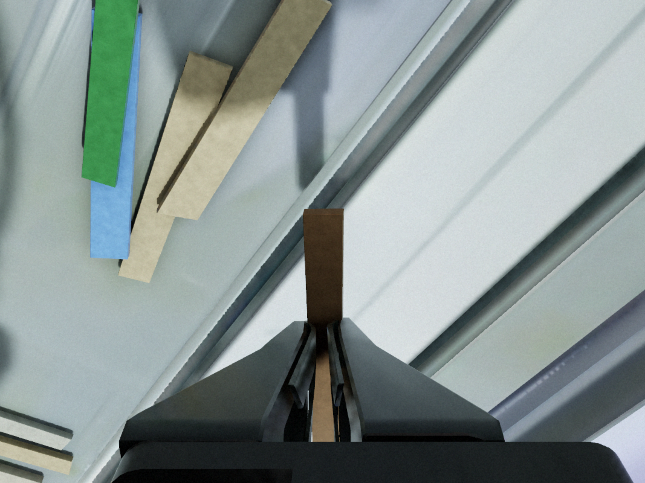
the blue strip at 113,203 depth from viewpoint = 7.9in
depth of the tan bar at 42,460 = 11.3in
the tan bar at 42,460 to the light wooden stick at 205,154 straight line = 7.5in
estimated depth of the light wooden stick at 205,154 = 7.5in
direct distance the pale grey bar at 28,427–point 46,436 = 0.4in
camera range gap the pale grey bar at 28,427 over point 116,223 = 2.7in
farther target (point 288,9, point 46,436) = point 46,436
measured depth of point 426,442 = 3.2in
